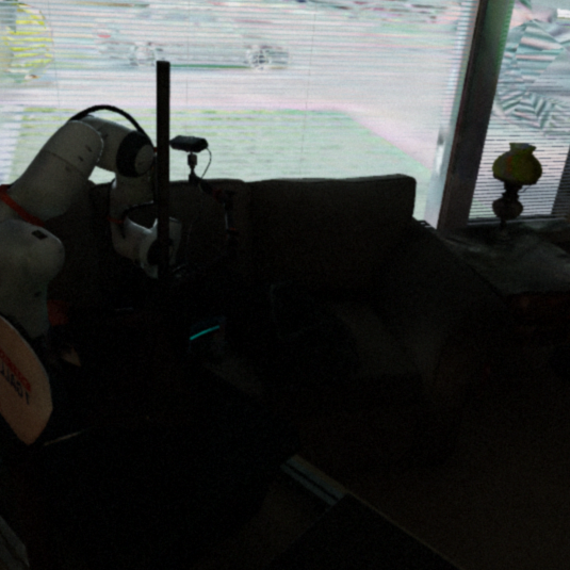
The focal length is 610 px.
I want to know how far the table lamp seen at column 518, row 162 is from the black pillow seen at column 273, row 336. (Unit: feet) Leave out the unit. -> 4.4
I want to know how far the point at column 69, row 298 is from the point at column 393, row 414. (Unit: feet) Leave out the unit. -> 4.0
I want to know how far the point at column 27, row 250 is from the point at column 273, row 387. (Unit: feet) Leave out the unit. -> 3.3
